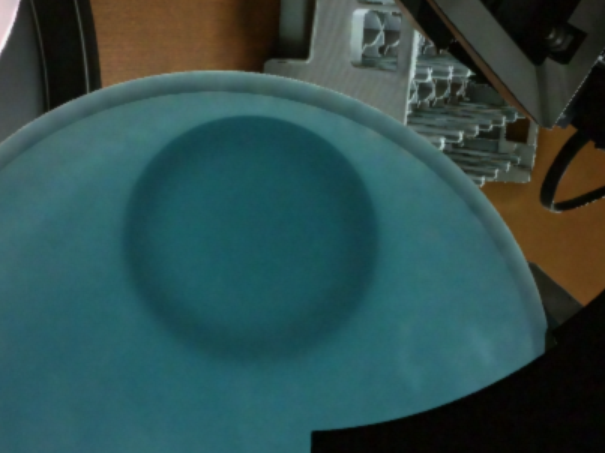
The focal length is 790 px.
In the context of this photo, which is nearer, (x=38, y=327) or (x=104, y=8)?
(x=38, y=327)

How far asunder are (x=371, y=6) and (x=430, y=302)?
39.0 centimetres

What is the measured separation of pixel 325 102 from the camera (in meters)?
0.083

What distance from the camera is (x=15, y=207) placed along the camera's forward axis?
0.102 meters

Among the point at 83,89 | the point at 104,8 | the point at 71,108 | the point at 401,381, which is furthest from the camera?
the point at 104,8

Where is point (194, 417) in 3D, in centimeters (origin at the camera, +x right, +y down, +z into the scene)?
(-2.1, 3.7, 15.0)

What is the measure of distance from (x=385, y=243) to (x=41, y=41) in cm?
23.9

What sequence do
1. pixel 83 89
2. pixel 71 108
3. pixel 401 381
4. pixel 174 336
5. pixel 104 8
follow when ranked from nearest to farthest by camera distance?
pixel 71 108, pixel 401 381, pixel 174 336, pixel 83 89, pixel 104 8

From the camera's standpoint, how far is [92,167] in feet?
0.400

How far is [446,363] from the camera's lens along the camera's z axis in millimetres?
122

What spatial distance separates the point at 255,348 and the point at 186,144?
1.87 inches

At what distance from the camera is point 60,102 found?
353 mm

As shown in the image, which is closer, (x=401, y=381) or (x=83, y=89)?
(x=401, y=381)

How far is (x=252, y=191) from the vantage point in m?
0.170

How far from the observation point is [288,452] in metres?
0.141

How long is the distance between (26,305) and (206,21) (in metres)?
0.368

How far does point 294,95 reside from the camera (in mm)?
82

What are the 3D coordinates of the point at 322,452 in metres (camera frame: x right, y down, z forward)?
(0.000, 0.005, 0.018)

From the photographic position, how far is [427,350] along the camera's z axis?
0.131m

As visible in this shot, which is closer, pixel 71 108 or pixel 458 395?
pixel 71 108

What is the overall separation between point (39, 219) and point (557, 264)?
93.9cm

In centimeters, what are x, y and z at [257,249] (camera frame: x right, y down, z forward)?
(-1.0, 0.5, 17.3)

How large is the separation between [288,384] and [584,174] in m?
0.856
